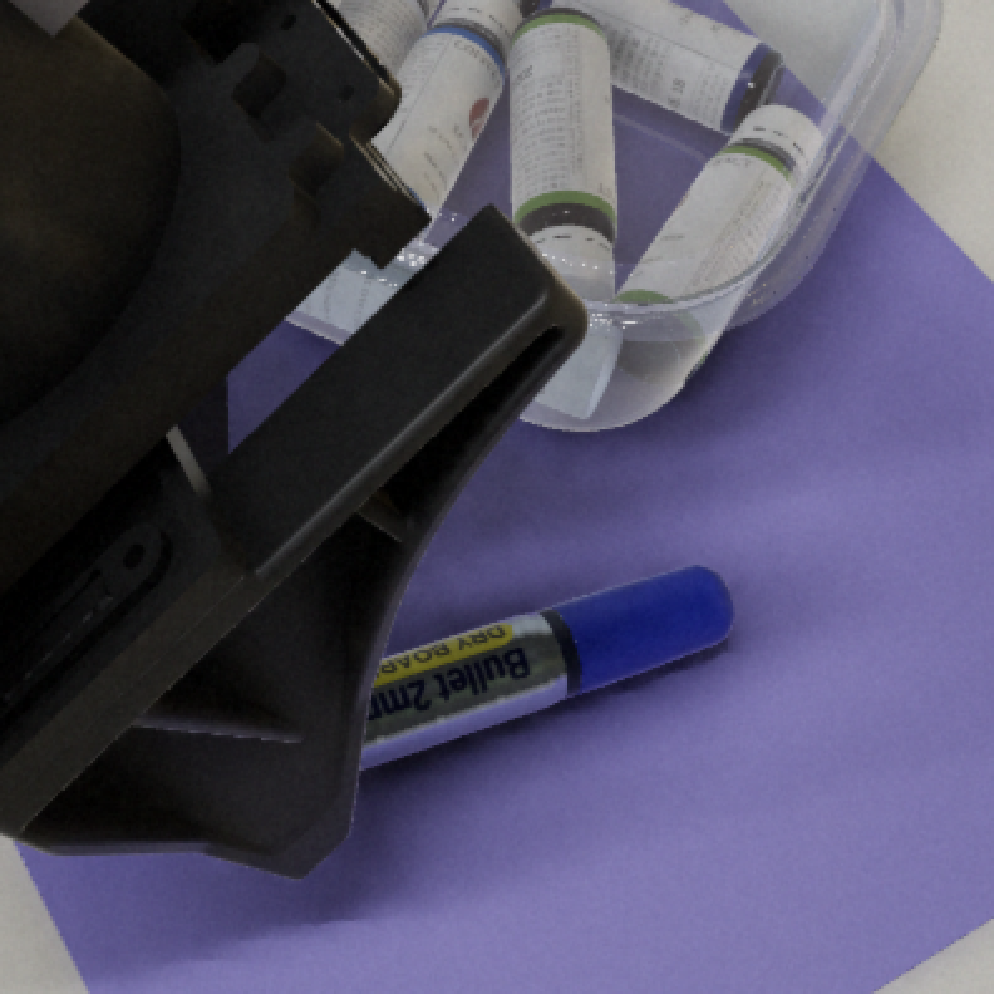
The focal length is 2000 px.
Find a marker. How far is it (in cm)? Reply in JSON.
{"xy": [432, 704], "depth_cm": 37.7}
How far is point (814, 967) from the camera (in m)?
0.370
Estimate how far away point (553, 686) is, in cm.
38.6
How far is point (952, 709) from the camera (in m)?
0.406
